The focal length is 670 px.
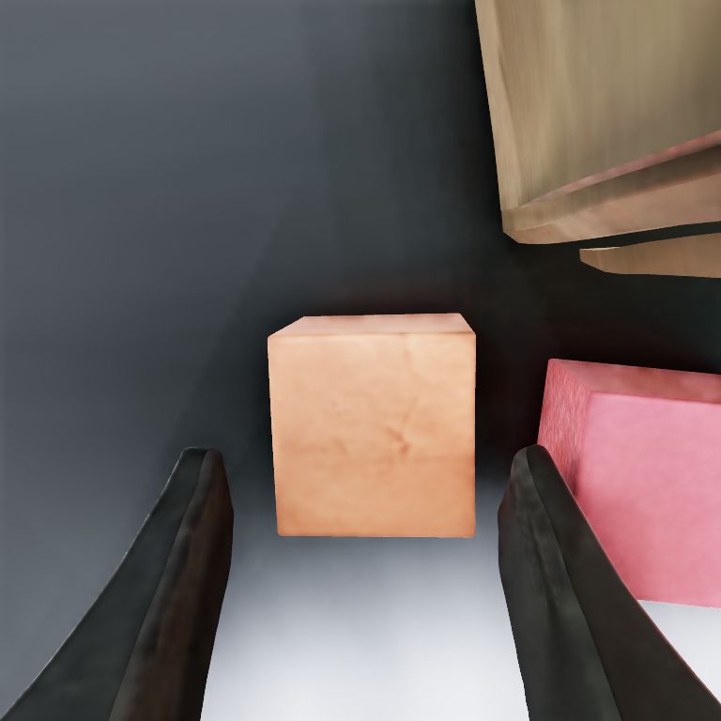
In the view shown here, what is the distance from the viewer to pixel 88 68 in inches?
5.45

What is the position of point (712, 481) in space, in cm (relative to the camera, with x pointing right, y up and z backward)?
(5.7, -1.9, -10.8)

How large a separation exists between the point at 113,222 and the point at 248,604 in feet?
0.299

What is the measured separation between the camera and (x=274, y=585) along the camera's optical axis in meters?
0.154

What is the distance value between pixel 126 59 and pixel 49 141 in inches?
0.94

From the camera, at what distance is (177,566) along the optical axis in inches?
3.68

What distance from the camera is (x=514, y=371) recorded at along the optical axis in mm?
141

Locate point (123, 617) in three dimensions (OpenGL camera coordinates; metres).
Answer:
(-0.031, -0.033, -0.086)

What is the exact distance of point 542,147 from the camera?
0.238 ft

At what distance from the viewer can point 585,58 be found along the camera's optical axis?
0.051 m

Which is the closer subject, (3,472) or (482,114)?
(482,114)

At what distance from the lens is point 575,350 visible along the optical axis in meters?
0.140

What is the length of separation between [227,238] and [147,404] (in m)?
0.041

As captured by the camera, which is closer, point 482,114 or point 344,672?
point 482,114

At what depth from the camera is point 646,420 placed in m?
0.107

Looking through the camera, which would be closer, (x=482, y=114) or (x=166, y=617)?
(x=166, y=617)

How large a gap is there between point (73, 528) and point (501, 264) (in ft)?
0.374
